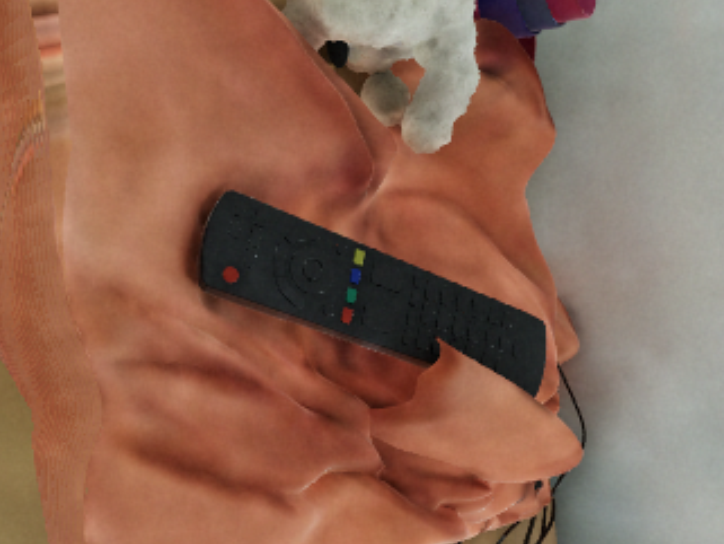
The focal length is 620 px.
**Estimate the camera's range to the point at 7,188.**
Around 270 millimeters

**Estimate the camera's range to the point at 168,504.**
Around 247 millimeters

**Estimate the camera's range to the point at 116,393.**
Around 249 millimeters

**Estimate the camera's range to the point at 127,7.**
Around 289 millimeters

**Estimate the camera's range to the point at 420,23.**
Around 376 millimeters

